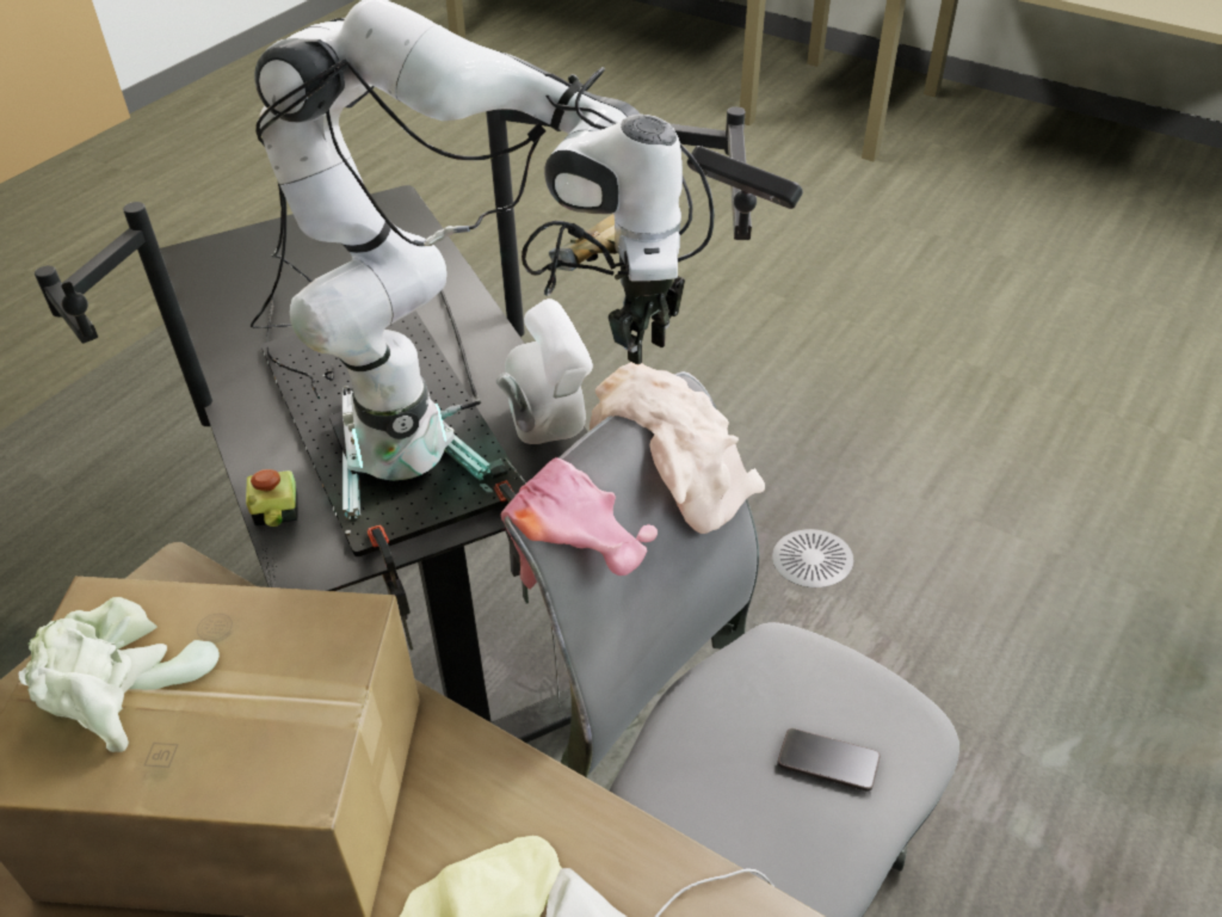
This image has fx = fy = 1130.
What is the depth value of the pale green cloth @ (63, 656)? Answer: Approximately 1.40 m
I need the width of the stop button. Answer: Approximately 0.08 m
Work out how far the stop button is from the camera's viewpoint. Answer: Approximately 1.84 m
